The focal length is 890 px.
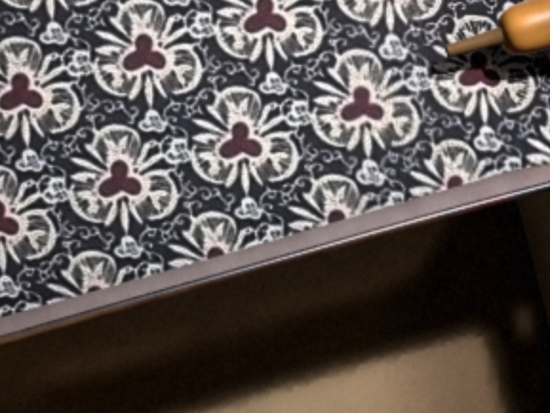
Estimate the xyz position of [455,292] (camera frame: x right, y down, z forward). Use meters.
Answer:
(0.070, 0.034, 0.353)

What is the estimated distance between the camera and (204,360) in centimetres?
33.8

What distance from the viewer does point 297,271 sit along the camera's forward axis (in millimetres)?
345

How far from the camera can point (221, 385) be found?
33.9cm

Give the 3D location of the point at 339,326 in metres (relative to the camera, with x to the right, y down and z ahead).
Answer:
(0.025, 0.047, 0.346)

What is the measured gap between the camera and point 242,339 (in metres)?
0.340

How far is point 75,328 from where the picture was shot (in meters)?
0.331

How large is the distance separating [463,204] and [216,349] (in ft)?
0.430

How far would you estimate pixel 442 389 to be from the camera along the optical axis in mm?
350

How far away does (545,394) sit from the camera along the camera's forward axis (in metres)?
0.356

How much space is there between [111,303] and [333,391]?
0.463 ft

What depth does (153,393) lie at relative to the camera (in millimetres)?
335

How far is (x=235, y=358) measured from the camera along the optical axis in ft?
1.115

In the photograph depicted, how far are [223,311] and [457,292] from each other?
9.2 cm

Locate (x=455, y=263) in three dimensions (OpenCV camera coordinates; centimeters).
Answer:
(7.0, 2.3, 35.3)
